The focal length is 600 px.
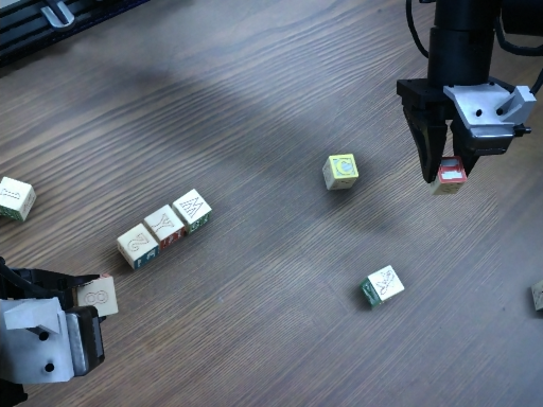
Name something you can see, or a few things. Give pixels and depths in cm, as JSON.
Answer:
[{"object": "white block", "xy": [388, 283], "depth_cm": 63.2}]

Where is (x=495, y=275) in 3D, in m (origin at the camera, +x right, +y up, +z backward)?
(0.259, -0.083, -0.694)

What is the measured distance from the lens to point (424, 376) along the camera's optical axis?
629mm

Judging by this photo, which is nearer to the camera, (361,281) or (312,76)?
(361,281)

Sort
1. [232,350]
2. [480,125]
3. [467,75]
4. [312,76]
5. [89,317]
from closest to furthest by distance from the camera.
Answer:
[89,317], [480,125], [467,75], [232,350], [312,76]

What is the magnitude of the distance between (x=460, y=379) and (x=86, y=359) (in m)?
0.419

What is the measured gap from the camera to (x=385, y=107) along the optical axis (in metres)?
0.764

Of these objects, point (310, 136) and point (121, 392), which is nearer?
point (121, 392)

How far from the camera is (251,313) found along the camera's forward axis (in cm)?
62.3

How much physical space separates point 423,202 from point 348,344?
0.657 feet

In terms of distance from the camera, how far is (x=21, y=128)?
0.661 m

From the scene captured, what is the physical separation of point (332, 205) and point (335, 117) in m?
0.121

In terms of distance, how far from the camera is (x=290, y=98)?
74.3 centimetres

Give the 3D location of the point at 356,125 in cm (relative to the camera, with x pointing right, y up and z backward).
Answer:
(10.6, 9.7, -74.4)

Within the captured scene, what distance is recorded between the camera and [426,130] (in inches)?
22.48

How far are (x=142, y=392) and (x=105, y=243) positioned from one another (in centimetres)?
15.7

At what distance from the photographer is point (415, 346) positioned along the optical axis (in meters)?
0.641

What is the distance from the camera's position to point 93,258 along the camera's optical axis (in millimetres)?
617
